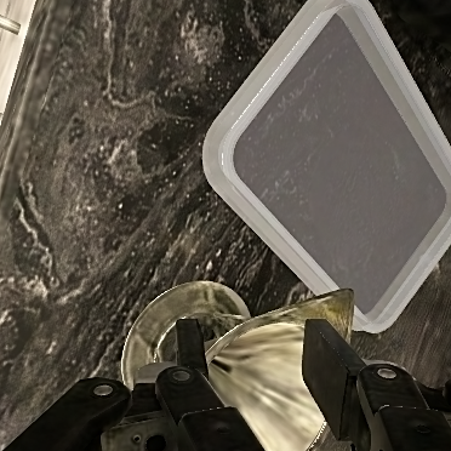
| sensor-to-plastic container lid located at 366,144 distance (cm) | 36.3 |
| pixel 47,376 forward offset from fingertips along the gripper's pointing direction (cm) | 12.0 |
| pixel 103,36 camera depth (cm) | 26.7 |
| claw tip to pixel 154,1 distance (cm) | 19.7 |
| pre-approach gripper alignment for the plastic container lid located at 366,144 (cm; use signs: + is right and down) | [11.6, -5.1] |
| finger alignment to pixel 103,36 (cm; positive means right and down) | [-5.7, -10.9] |
| pixel 47,376 left/right from fingers (cm; use signs: + is right) | -9.5 |
